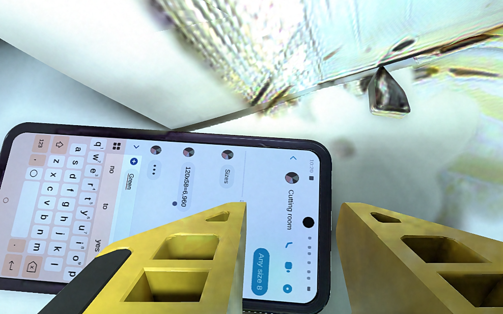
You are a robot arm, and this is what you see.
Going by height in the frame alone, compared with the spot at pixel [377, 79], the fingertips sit lower.
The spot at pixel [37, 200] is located 12.5 cm from the end effector's fingertips.
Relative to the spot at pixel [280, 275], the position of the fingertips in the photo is higher.
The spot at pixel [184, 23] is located 6.1 cm from the end effector's fingertips.
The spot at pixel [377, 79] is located 10.0 cm from the end effector's fingertips.
